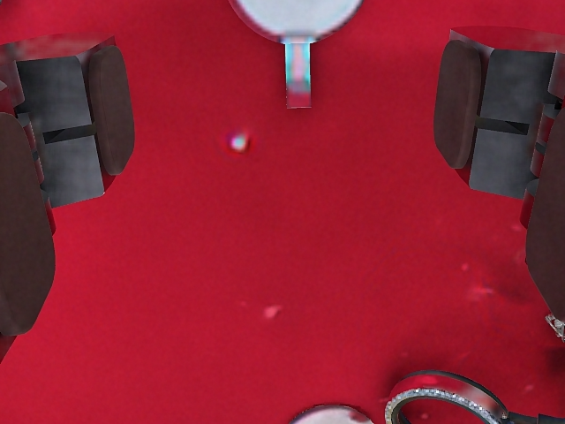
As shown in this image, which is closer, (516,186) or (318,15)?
(516,186)

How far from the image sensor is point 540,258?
79 millimetres

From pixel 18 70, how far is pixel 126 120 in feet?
0.123

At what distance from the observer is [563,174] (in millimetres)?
72

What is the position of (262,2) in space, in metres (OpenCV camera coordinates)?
(-0.008, -0.084, 0.199)

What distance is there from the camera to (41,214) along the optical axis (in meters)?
0.080

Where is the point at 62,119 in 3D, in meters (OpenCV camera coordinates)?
(-0.048, -0.020, 0.109)

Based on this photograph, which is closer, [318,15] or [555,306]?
[555,306]

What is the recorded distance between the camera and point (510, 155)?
0.370 ft

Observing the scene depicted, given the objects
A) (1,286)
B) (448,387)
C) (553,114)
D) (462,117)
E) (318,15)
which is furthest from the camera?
(448,387)

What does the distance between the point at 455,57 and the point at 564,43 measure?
24 millimetres

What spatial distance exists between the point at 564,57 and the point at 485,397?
214mm

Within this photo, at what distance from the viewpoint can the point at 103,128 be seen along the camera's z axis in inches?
4.55

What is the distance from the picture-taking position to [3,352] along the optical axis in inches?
2.70

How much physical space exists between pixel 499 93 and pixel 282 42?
11.6 centimetres

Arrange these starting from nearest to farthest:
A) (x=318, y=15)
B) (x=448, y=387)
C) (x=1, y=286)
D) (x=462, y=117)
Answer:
(x=1, y=286), (x=462, y=117), (x=318, y=15), (x=448, y=387)

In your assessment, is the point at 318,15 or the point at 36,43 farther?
the point at 318,15

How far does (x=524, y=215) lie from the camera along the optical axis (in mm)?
106

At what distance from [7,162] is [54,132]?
0.048m

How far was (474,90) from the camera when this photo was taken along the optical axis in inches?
4.45

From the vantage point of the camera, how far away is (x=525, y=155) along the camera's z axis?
11.1cm

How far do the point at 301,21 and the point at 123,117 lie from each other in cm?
10.0

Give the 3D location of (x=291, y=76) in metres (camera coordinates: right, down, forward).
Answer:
(0.004, -0.057, 0.207)
